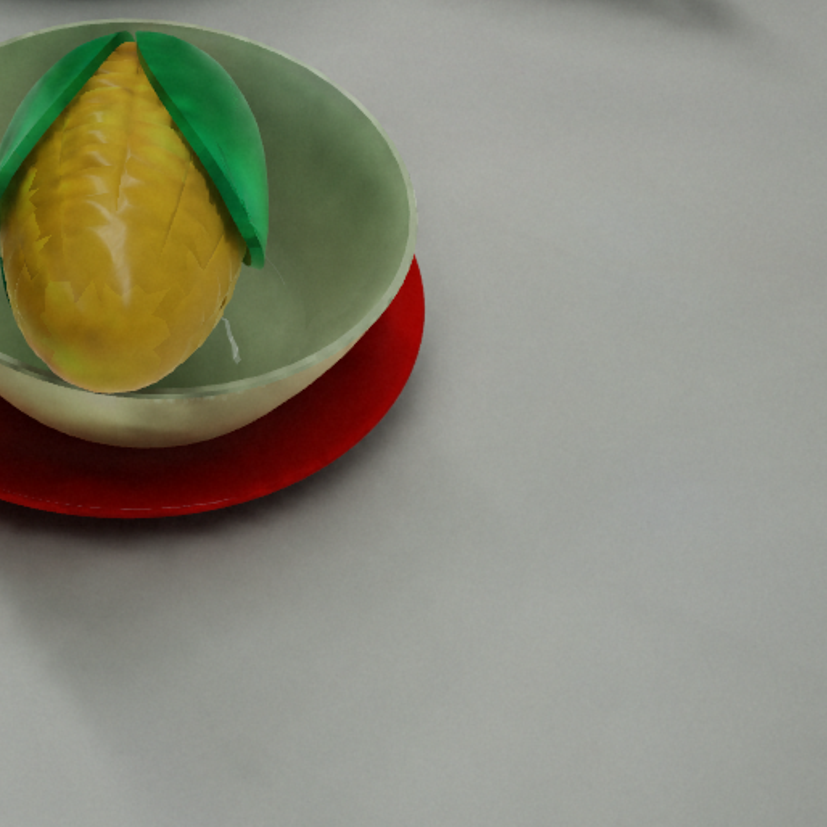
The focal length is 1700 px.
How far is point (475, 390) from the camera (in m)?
0.28
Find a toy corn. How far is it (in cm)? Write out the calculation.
Pixel: (103, 139)
Edge pixels: (11, 120), (233, 293)
Apparent size = sqrt((233 - 11)^2 + (293 - 120)^2) = 281 px
True size ≈ 4.0 cm
Depth = focal length * true size / apparent size = 1700 * 4.0 / 281 = 24.2 cm
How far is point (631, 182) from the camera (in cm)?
32.6
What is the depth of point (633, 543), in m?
0.26
